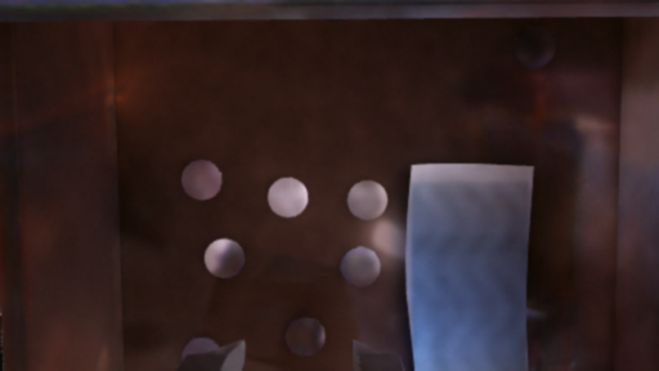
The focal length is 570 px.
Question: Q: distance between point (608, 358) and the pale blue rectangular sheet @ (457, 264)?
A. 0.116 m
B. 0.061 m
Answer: A

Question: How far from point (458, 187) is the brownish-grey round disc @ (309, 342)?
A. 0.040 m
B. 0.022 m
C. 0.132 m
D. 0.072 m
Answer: C

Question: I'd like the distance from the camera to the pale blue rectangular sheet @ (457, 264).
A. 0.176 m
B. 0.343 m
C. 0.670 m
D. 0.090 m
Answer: B

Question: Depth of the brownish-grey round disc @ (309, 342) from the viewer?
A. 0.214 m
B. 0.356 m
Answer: B

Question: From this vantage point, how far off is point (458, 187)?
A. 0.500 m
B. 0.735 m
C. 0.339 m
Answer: C

